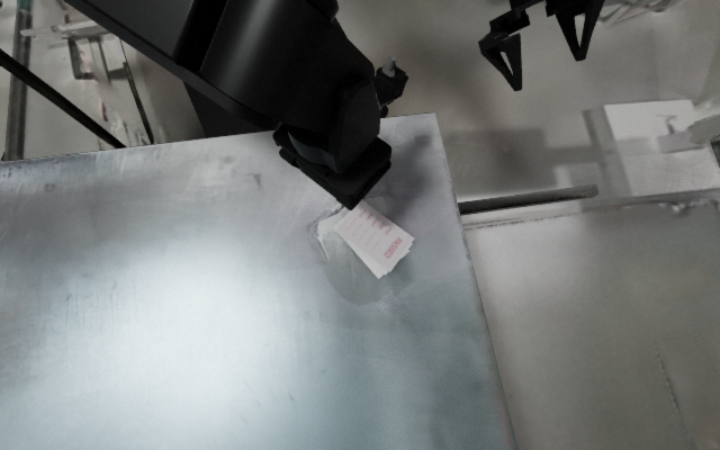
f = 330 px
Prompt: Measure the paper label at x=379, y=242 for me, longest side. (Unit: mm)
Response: Approximately 89 mm

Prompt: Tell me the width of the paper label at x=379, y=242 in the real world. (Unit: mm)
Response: Approximately 57 mm

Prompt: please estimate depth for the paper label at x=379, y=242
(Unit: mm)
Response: Approximately 441 mm

